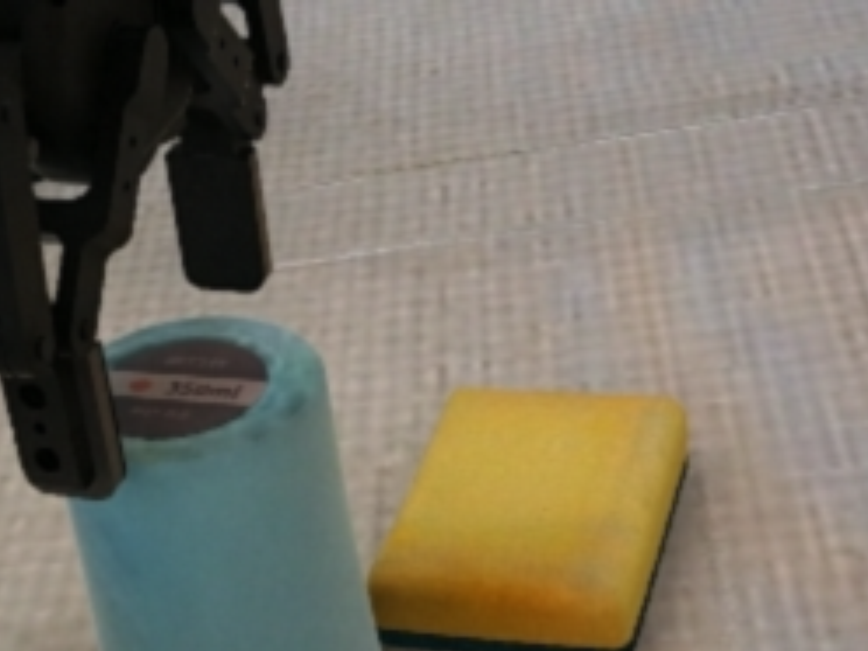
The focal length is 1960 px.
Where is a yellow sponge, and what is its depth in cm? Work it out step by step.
Pixel: (537, 505)
Opposite edges: (399, 514), (667, 533)
Apparent size = sqrt((667 - 399)**2 + (533 - 514)**2) = 269 px
Actual size ~ 7.6 cm
Distance = focal length * actual size / apparent size = 1960 * 7.6 / 269 = 55.4 cm
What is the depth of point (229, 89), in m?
0.447
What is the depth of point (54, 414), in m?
0.412
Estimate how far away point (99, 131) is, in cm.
39.8
